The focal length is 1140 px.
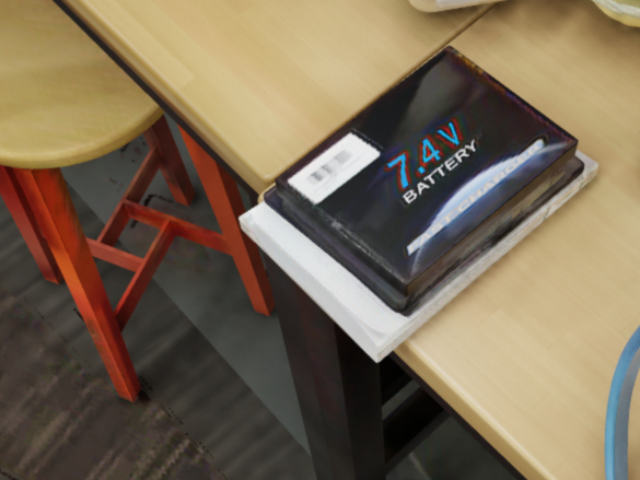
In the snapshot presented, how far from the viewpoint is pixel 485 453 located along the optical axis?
1.757 meters

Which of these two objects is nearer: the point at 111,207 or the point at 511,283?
the point at 511,283

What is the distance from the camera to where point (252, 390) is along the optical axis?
182.9cm

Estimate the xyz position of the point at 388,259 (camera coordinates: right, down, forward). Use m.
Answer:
(0.046, 0.013, 0.753)

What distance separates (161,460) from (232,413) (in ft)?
0.436

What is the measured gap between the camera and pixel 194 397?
1.830 m

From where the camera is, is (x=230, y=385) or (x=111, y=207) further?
(x=111, y=207)

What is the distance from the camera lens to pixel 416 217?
76.7 centimetres

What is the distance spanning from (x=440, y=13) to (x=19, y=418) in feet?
3.866

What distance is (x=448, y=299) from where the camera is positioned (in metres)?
0.792

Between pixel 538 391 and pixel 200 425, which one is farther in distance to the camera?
pixel 200 425

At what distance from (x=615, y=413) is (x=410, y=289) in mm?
155

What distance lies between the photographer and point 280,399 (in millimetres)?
1819

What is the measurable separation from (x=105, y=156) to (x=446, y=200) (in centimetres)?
138.0

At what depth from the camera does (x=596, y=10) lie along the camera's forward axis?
0.913 meters

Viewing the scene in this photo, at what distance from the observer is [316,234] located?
0.789 metres

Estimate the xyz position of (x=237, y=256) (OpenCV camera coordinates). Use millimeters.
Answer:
(-125, 25, 1727)
